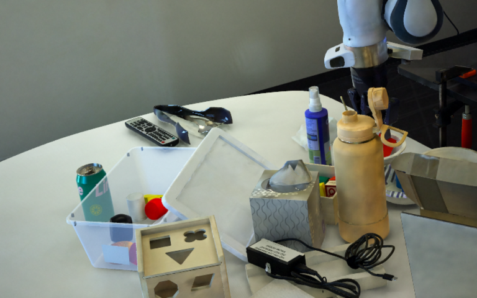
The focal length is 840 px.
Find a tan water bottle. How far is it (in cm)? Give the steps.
Pixel: (358, 185)
Edge pixels: (336, 190), (385, 186)
Span in pixels = √((385 - 336)² + (190 - 186)²) = 49 px
Actual span ≈ 8.9 cm
Depth = focal length × actual span / span in pixels = 840 × 8.9 / 49 = 152.6 cm
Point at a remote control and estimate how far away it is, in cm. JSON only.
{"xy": [143, 128], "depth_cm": 215.0}
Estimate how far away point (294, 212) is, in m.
1.498
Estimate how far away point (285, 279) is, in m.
1.400
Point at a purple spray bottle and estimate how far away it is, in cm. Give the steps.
Pixel: (321, 128)
Edge pixels: (306, 135), (329, 133)
Span in pixels = √((329 - 306)² + (135 - 133)²) = 23 px
Actual span ≈ 5.0 cm
Depth = focal length × actual span / span in pixels = 840 × 5.0 / 23 = 182.6 cm
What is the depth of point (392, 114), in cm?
173.5
